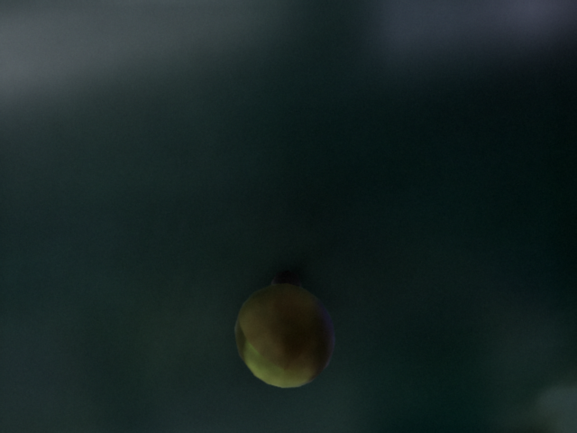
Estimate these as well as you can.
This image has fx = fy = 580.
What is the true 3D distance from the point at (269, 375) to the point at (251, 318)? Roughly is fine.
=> 1 cm
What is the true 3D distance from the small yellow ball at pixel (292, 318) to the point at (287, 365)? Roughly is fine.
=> 1 cm
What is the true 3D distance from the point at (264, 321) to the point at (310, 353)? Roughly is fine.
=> 1 cm
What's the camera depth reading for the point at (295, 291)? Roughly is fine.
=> 12 cm
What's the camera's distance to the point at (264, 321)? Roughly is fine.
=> 11 cm
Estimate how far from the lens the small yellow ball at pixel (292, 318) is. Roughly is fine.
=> 11 cm
